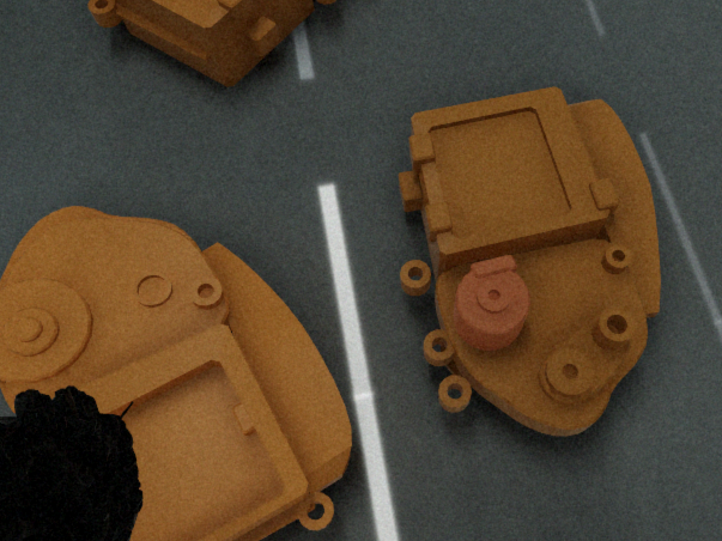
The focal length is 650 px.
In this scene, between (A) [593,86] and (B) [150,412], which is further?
(A) [593,86]

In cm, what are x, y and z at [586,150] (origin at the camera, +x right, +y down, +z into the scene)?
(6.6, -3.6, 18.6)

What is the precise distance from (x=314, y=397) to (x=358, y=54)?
0.13 meters

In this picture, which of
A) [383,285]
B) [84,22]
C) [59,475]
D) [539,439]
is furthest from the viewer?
[84,22]

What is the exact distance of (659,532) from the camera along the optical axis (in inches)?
6.34

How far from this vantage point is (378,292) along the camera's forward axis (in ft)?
0.64

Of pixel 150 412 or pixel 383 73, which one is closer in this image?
pixel 150 412

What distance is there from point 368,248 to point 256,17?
0.09 m

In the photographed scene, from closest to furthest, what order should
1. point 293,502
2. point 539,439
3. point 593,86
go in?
point 293,502, point 539,439, point 593,86

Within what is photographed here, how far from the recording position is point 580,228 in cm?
17.3

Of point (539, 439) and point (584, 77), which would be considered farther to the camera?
point (584, 77)

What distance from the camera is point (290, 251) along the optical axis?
20.4 cm

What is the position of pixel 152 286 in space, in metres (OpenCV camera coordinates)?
(-0.051, 0.004, 0.173)

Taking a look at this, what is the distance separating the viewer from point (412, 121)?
0.19 m

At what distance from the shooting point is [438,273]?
0.18 metres

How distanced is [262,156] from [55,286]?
0.08 meters

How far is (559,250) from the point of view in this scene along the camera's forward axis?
0.18 meters

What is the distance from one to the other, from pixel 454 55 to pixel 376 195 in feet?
0.21

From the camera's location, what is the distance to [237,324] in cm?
17.1

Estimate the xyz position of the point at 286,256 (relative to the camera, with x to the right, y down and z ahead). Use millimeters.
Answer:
(-22, -4, 204)

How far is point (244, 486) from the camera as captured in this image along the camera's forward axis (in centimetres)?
15.4

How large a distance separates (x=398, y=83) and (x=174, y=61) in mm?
78

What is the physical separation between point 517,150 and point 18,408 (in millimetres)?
146
